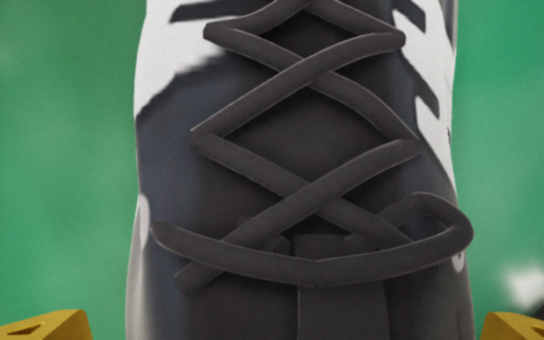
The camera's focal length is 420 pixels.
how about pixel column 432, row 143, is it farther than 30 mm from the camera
Yes
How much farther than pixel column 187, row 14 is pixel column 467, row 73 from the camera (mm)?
Roughly 66 mm
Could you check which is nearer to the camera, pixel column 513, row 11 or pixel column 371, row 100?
Pixel column 371, row 100
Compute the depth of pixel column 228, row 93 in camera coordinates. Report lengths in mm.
Roughly 65 mm
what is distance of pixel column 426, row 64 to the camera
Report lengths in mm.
Roughly 77 mm
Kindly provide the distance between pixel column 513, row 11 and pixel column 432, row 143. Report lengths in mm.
Roughly 92 mm
